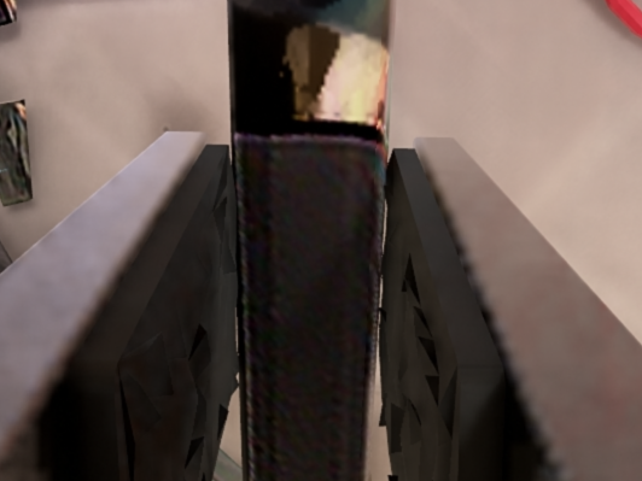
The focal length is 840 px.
Where along the depth axis is point column 342, row 172, counting from the camera? (in cm) Roughly is fine.
=> around 7 cm
Tell me if point column 398, row 400 is nearer to the camera than 5 cm.
=> no
In this picture, how far from the camera is point column 247, row 318? (in cm) Roughly is fine.
=> around 8 cm
How far off is point column 352, row 141 from whoever took this picture? (in cm) Roughly is fine.
=> around 7 cm
Which sits in front relative to the camera, point column 590, row 457 or point column 287, row 212?
=> point column 590, row 457
From this vantage point, how far off is point column 186, row 165? (in cm) Roughly is fine.
=> around 7 cm
